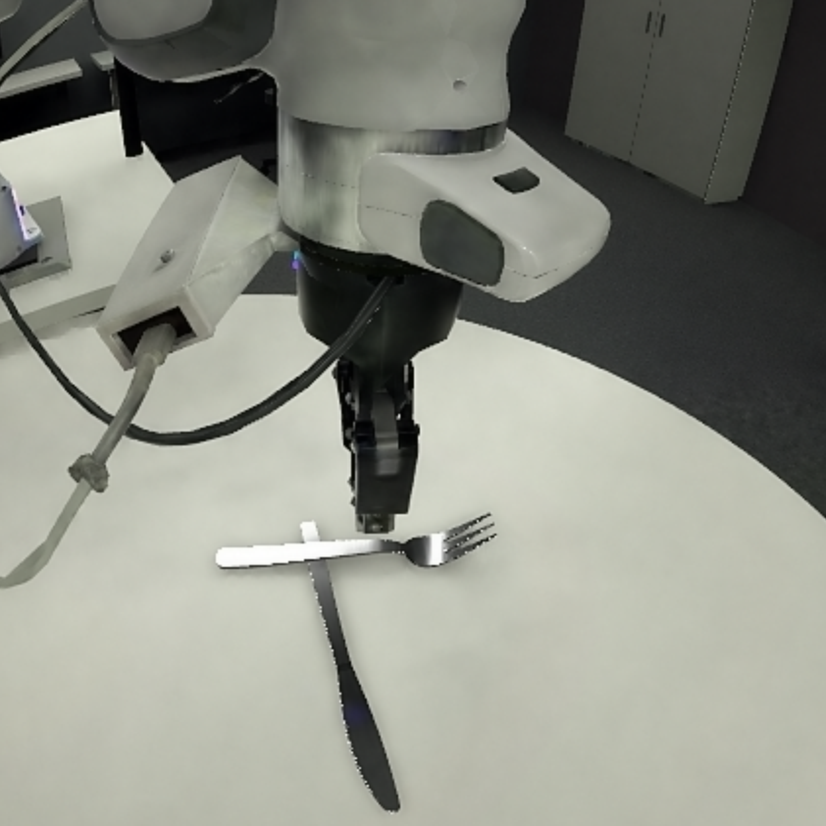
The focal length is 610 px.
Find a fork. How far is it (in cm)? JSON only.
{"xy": [432, 558], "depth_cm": 40.3}
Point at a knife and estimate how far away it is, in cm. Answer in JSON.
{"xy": [379, 770], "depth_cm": 29.9}
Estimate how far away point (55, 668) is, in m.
0.316
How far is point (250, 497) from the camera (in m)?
0.432
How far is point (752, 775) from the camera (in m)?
0.301
